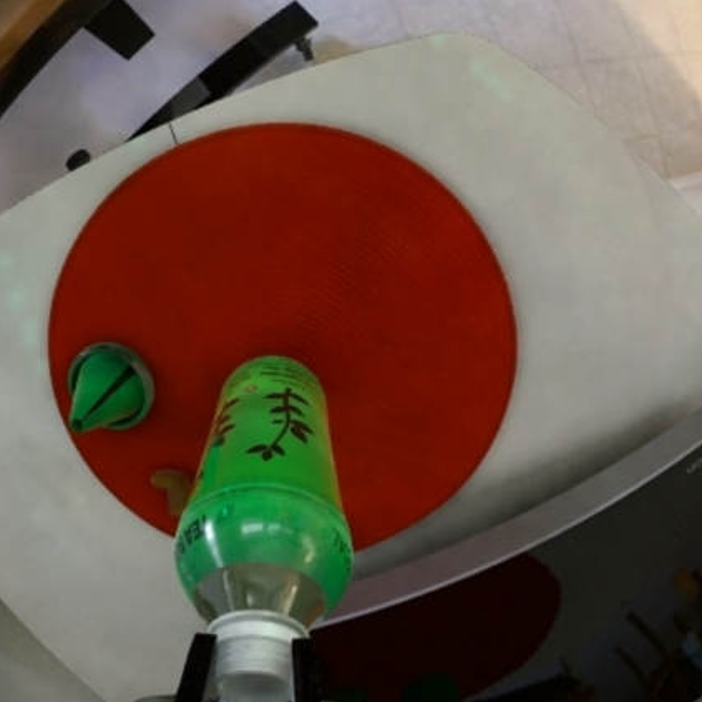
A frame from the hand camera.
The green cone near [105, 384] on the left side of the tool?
Yes

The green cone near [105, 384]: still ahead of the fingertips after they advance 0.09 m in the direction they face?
Yes

